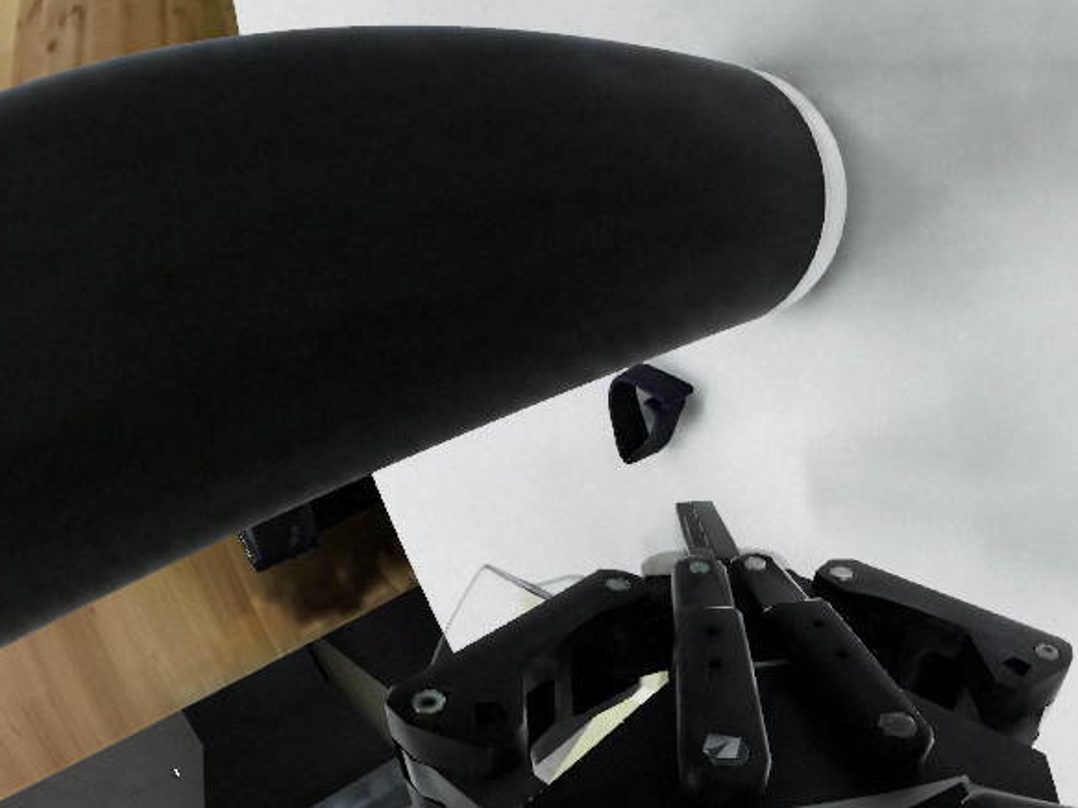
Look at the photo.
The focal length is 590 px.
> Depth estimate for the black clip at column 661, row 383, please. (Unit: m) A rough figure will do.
0.19 metres
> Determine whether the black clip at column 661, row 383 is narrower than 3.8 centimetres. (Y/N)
Y
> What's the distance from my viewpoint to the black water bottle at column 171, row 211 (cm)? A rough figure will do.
4 centimetres
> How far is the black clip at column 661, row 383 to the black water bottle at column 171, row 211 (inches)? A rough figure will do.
6 inches
